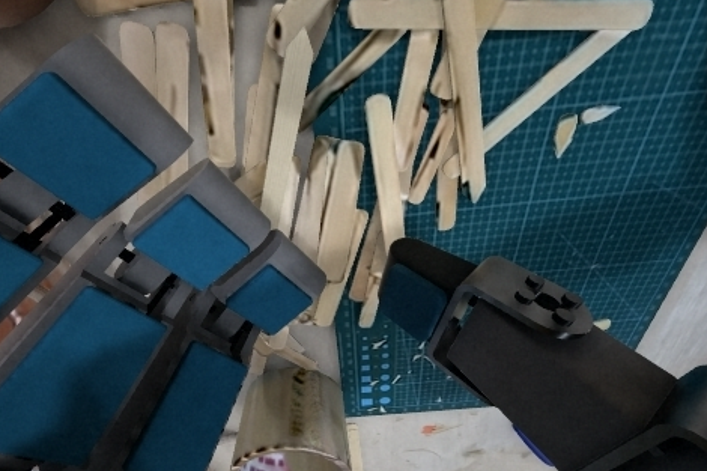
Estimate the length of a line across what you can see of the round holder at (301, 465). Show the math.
True span ≈ 7.5 cm
Opposite edges: (238, 437), (347, 437)
Span in the image = 347 - 238 = 109 px
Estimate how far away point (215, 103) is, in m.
0.14
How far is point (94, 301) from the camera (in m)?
0.07
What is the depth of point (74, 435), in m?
0.06
